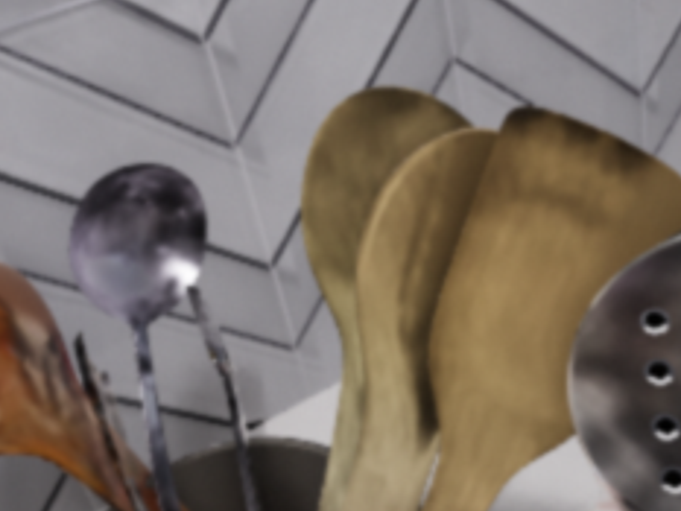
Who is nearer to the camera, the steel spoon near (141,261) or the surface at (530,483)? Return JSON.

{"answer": "steel spoon near (141,261)"}

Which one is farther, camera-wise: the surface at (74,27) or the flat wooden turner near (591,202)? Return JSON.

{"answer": "surface at (74,27)"}

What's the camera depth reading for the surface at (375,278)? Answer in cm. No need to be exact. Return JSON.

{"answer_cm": 26}

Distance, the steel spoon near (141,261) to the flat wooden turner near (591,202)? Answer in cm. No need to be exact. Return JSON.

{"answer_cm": 21}

